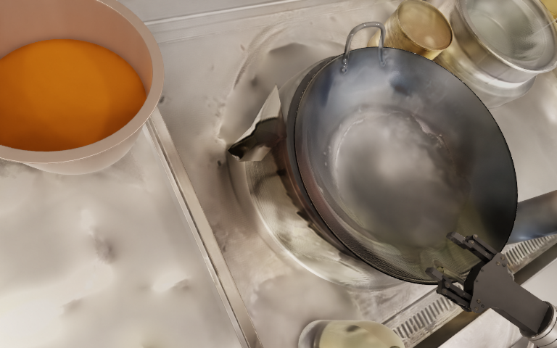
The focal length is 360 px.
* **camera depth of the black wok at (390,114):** 0.781 m
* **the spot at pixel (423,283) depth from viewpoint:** 0.577 m
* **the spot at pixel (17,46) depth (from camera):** 0.598 m
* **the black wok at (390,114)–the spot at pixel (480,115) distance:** 0.182 m
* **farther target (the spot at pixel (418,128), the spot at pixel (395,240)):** the spot at pixel (418,128)
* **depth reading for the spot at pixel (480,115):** 0.757 m
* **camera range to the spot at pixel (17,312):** 0.565 m
